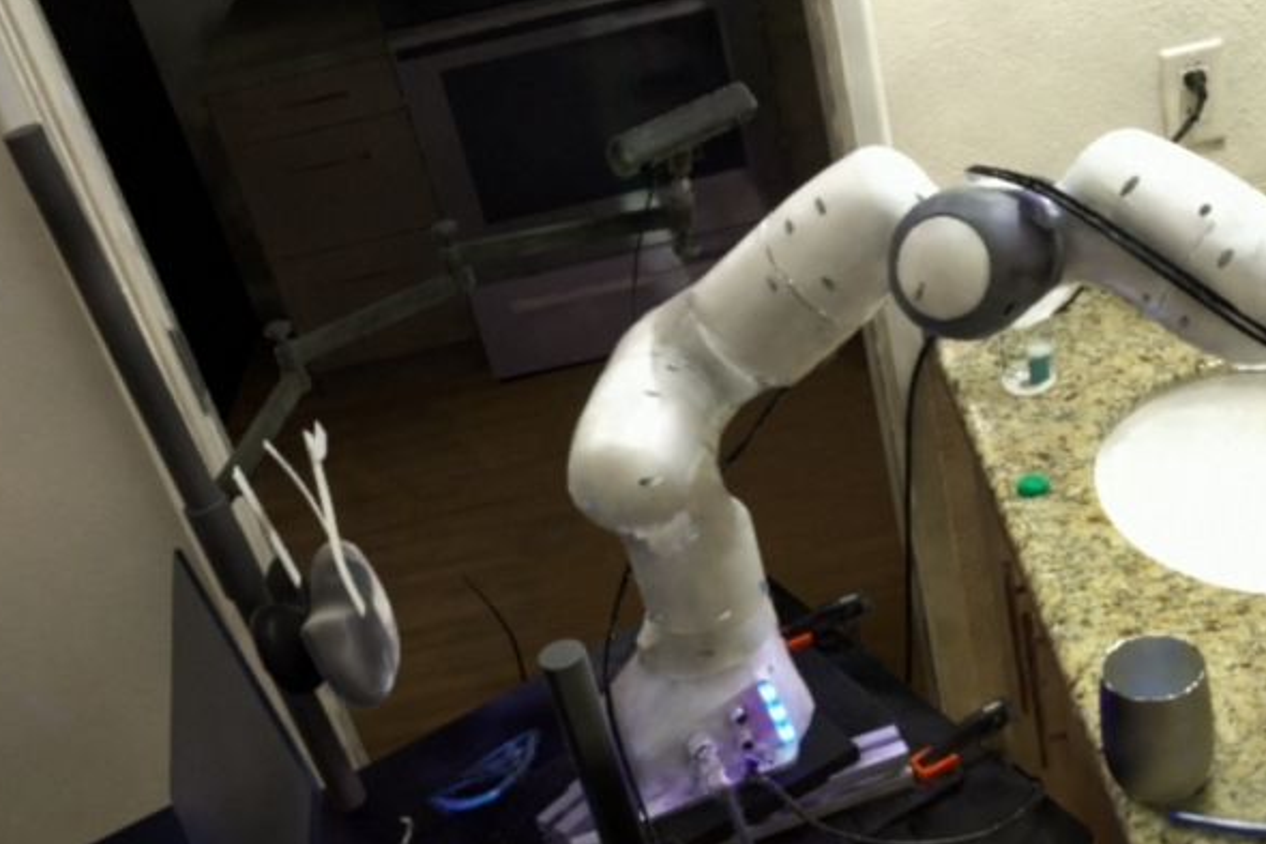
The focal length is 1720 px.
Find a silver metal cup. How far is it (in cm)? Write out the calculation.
Pixel: (1142, 686)
Edges: (1156, 634), (1156, 801)
Apparent span = 801 - 634 = 167 px
Real span ~ 12.8 cm
Depth = focal length * real span / apparent span = 1720 * 12.8 / 167 = 131.8 cm
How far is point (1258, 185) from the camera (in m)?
2.019
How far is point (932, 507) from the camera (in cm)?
220.5
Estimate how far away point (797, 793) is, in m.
1.515
